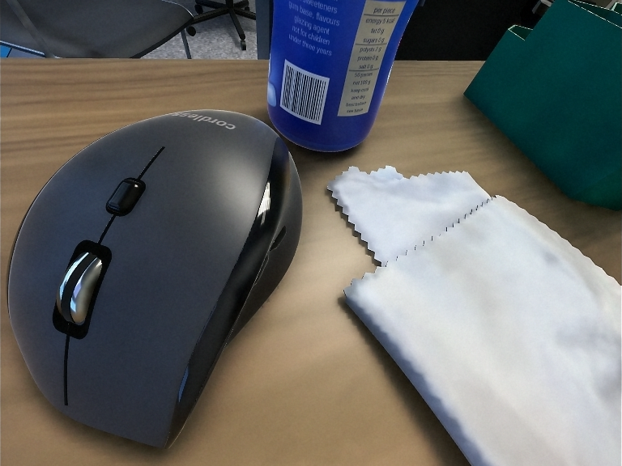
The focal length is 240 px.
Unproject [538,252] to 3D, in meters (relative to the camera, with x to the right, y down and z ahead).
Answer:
(0.092, 0.008, 0.097)

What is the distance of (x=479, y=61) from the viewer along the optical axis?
0.734 feet

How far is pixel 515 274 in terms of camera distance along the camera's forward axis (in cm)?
9.0

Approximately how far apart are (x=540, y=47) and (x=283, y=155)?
0.570 ft

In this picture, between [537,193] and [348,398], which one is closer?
[348,398]

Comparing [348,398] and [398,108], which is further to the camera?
[398,108]

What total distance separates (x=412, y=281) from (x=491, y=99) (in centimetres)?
16.2

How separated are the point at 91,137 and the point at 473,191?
0.184 meters

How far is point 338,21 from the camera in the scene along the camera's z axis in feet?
0.255

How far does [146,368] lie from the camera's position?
0.164ft

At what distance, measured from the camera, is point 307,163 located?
0.121m

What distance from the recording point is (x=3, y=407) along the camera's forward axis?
0.199 feet

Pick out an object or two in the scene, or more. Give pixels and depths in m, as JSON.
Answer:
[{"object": "black mouse", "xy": [116, 235], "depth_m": 0.051}]

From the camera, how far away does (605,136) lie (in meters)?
0.120

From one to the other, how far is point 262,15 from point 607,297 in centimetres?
48.2

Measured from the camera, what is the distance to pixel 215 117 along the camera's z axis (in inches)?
2.84

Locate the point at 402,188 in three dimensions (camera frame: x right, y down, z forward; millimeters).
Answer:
(44, -22, 116)

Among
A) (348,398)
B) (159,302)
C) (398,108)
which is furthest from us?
(398,108)
